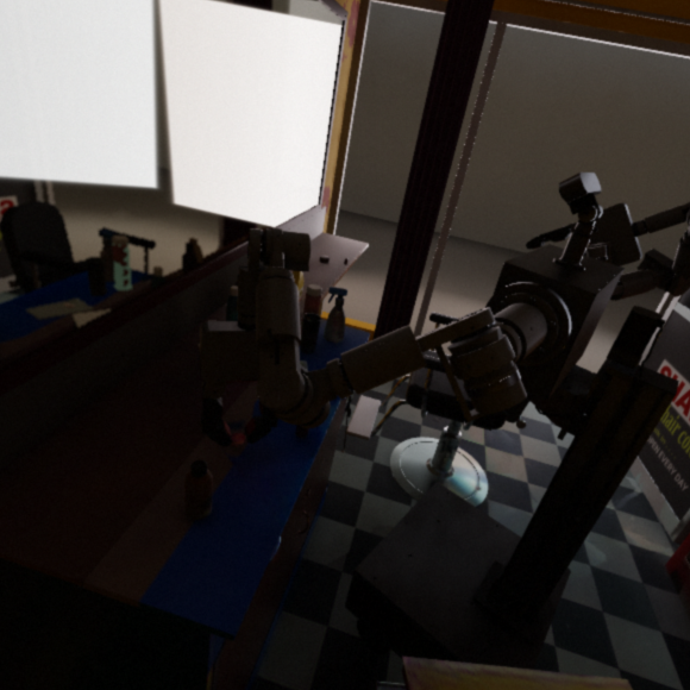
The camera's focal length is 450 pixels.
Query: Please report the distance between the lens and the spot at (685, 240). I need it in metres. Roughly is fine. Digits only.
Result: 1.21
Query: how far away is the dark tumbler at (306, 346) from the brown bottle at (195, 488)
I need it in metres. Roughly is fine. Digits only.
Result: 0.69
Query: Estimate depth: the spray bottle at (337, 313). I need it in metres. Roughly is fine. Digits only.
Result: 1.51
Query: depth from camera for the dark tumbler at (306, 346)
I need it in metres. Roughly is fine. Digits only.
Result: 1.44
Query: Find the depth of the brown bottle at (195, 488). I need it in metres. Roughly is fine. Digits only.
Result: 0.81
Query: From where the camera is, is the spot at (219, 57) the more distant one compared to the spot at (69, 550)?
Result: Yep
